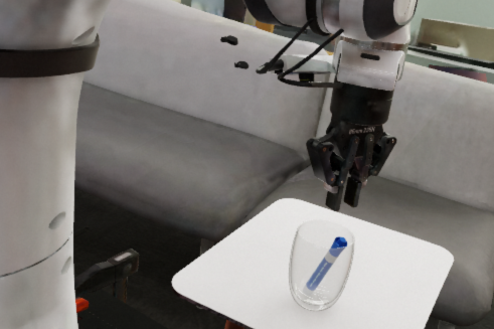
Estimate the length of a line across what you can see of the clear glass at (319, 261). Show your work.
Actual span ≈ 13.0 cm
Edge pixels: (310, 310), (328, 220)
Span in the image = sqrt((328 - 310)^2 + (310 - 220)^2) = 92 px
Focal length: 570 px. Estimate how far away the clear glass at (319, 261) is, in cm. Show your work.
Depth = focal length * actual span / span in the image = 570 * 13.0 / 92 = 80.5 cm
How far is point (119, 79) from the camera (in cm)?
226.0
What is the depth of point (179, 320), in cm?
170.4
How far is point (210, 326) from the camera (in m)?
1.70
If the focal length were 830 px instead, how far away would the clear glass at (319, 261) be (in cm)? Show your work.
Depth = focal length * actual span / span in the image = 830 * 13.0 / 92 = 117.3 cm
